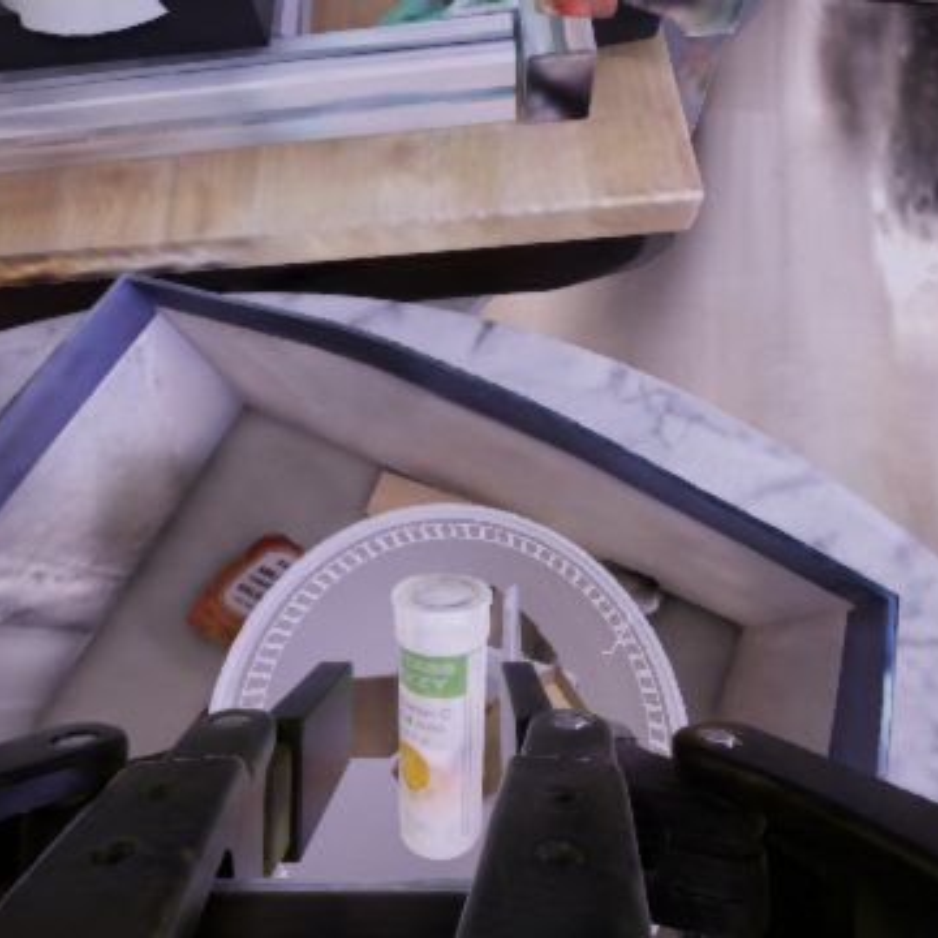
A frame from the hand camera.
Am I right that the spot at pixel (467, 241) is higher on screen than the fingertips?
yes

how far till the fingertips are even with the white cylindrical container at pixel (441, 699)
0.052 m

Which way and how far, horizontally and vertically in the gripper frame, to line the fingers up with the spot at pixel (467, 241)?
right: 0.008 m, up: 0.205 m

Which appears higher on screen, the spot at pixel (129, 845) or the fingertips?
the fingertips

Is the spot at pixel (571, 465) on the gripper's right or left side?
right

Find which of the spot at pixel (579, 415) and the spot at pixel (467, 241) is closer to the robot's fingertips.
the spot at pixel (579, 415)

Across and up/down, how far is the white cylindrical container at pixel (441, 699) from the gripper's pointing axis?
right: 0.001 m, down: 0.015 m

